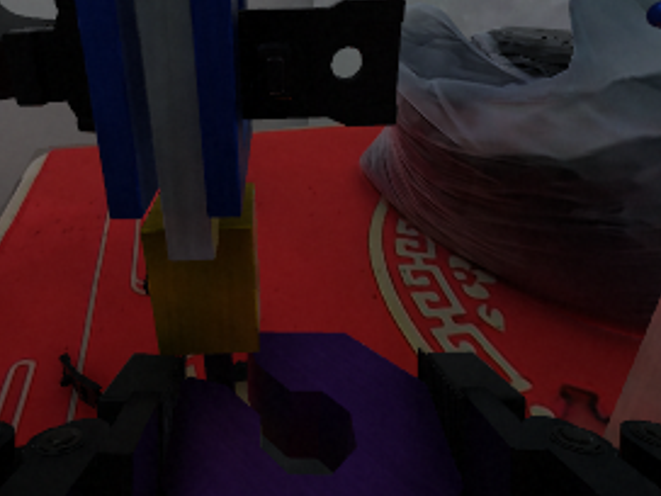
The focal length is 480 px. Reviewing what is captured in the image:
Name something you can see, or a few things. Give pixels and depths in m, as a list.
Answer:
- small weight (224,492): 0.066 m
- black notched bar (273,49): 0.052 m

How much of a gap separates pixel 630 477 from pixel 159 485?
0.05 m

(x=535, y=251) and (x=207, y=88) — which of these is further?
(x=535, y=251)

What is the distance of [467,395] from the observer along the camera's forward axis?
0.233 feet

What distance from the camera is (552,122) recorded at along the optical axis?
0.888ft

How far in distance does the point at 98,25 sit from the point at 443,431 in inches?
2.77

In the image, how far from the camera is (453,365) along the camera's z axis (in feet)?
0.26

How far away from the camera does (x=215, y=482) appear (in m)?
0.07

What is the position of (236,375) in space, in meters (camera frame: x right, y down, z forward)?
(-0.068, 0.081, 0.336)

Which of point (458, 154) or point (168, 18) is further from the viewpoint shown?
point (458, 154)

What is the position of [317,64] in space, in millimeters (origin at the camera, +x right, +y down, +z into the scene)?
(-2, -24, 59)

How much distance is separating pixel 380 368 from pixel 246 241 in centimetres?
3.4

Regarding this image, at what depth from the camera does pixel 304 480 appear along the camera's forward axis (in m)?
0.07

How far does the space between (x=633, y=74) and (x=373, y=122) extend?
23.8 centimetres

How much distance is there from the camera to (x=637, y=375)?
0.406 ft

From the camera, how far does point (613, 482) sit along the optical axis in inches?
2.17

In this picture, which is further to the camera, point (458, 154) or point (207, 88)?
point (458, 154)

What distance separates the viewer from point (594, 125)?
26.9 centimetres
